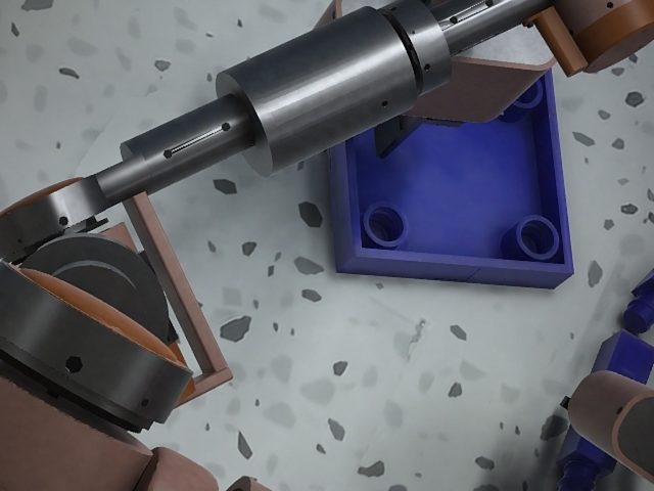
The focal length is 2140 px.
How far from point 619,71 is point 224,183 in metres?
0.34

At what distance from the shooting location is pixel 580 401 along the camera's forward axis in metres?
1.31

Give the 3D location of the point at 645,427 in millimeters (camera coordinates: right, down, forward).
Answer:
(187, 107, 1259)

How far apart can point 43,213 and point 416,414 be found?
0.44 m

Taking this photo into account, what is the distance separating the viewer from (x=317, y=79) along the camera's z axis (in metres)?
1.09

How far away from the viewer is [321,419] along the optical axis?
138.8 centimetres

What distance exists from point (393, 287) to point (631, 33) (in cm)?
35.6

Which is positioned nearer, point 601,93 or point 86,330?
point 86,330

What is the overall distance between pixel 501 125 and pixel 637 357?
19.2cm

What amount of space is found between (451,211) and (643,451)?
27.7cm

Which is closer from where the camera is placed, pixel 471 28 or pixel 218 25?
pixel 471 28

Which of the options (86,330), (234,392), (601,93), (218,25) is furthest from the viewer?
(601,93)

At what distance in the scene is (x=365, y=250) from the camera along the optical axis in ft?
4.62

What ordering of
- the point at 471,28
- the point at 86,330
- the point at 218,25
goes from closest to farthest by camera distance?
the point at 86,330 < the point at 471,28 < the point at 218,25

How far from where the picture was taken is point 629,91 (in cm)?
157.6

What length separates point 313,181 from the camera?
1451 millimetres

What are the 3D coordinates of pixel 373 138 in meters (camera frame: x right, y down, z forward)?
(0.032, -0.073, 1.473)

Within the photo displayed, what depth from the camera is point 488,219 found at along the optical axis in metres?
1.48

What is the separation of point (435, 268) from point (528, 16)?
1.036 ft

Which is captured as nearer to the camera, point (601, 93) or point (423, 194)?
point (423, 194)

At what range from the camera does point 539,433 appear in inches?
56.85

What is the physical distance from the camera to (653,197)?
154.9 centimetres

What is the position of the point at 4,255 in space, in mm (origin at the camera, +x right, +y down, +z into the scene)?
(-159, 5, 1059)
